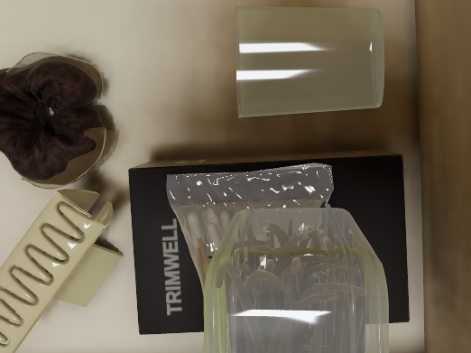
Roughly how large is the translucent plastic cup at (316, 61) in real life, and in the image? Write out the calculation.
Real size ~ 7.1 cm
Edge pixels: (234, 61), (384, 61)
Size in the image = 384 - 234 = 150 px
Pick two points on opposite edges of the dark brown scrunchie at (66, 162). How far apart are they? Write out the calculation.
Real size ~ 6.5 cm
Edge pixels: (25, 56), (67, 185)
Size in the image = sqrt((67 - 25)**2 + (185 - 56)**2) = 136 px
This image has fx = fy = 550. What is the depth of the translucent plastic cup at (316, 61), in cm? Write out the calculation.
Depth = focal length * real size / size in the image = 550 * 7.1 / 150 = 26.0 cm
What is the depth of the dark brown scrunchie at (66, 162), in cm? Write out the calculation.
Depth = focal length * real size / size in the image = 550 * 6.5 / 136 = 26.3 cm
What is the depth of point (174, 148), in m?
0.292
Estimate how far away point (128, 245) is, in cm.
29.5
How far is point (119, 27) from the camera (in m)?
0.289
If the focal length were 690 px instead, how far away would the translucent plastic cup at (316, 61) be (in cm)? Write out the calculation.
Depth = focal length * real size / size in the image = 690 * 7.1 / 150 = 32.7 cm
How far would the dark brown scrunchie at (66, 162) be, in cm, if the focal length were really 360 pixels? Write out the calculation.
Depth = focal length * real size / size in the image = 360 * 6.5 / 136 = 17.2 cm
